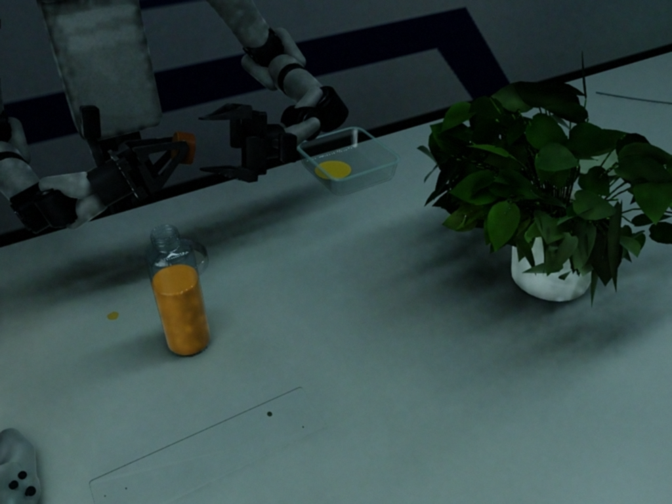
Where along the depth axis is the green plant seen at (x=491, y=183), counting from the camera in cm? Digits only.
84.8
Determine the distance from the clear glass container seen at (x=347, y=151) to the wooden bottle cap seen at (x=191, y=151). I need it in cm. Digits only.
55.9
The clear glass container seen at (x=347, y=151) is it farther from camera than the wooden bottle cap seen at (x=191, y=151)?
yes
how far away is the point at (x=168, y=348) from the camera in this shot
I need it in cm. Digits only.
94.5
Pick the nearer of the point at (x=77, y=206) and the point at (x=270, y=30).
point at (x=77, y=206)
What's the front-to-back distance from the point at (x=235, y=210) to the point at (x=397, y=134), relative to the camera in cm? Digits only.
24.6
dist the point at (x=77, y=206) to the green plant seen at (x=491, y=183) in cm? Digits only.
58.9
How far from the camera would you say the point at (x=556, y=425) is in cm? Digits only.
82.2
